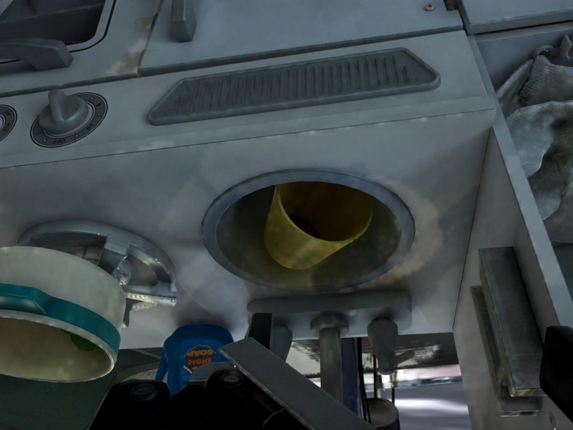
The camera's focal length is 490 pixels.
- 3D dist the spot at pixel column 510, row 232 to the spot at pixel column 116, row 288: 28.0 cm
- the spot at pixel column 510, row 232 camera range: 26.9 cm
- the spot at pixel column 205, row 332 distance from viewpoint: 49.6 cm
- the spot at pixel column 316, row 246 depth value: 35.7 cm
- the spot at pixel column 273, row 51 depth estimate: 35.9 cm
